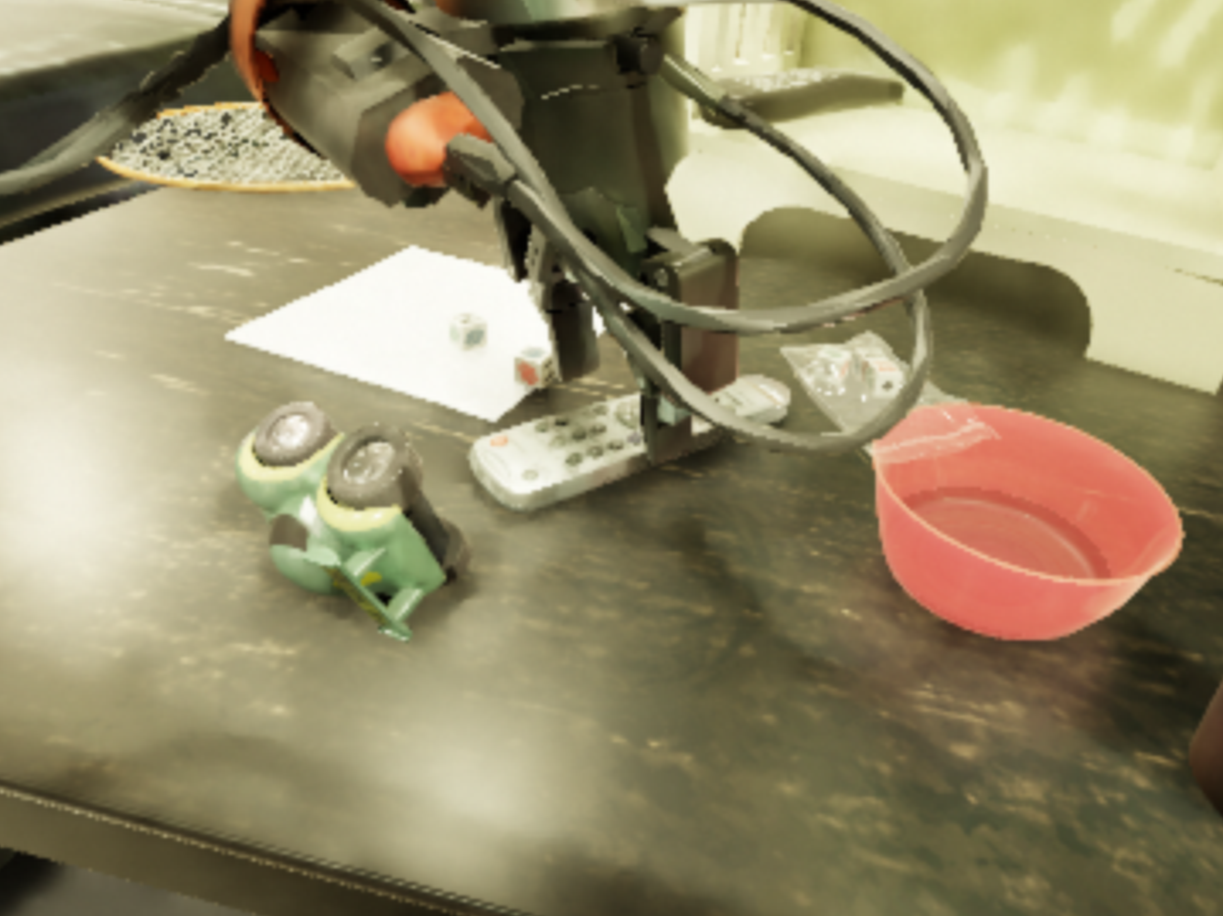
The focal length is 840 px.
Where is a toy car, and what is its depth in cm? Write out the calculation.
Pixel: (311, 492)
Opposite edges: (286, 405), (408, 615)
Size in pixels = √((408 - 286)² + (615 - 405)²) = 243 px
Physical size ≈ 8.5 cm
Distance from the camera = focal length × physical size / size in pixels = 840 × 8.5 / 243 = 29.4 cm
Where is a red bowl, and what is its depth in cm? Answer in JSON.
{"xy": [1081, 522], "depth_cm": 37.4}
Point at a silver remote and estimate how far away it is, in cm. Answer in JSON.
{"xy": [594, 454], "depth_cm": 36.7}
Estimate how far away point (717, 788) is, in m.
0.256
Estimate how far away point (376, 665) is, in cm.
27.9
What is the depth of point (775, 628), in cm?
31.6
